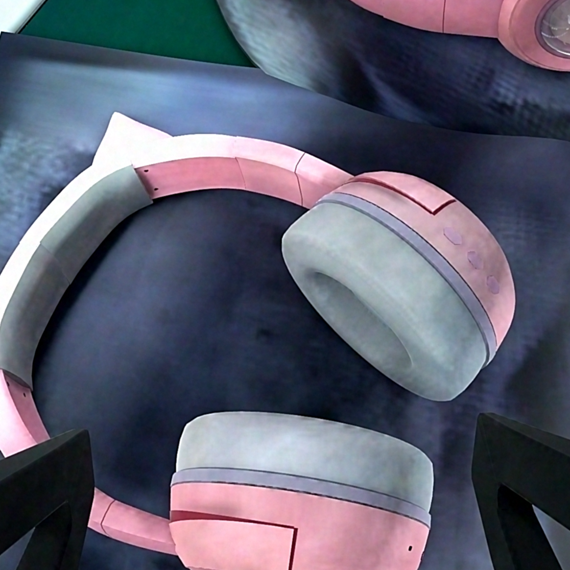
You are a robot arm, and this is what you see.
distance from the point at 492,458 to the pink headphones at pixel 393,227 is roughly 12.6 centimetres
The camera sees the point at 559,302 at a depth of 31.7 centimetres.
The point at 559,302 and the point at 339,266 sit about 13.2 centimetres from each other.
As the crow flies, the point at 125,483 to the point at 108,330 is 6.8 centimetres.
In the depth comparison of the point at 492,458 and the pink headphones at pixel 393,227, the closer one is the point at 492,458.
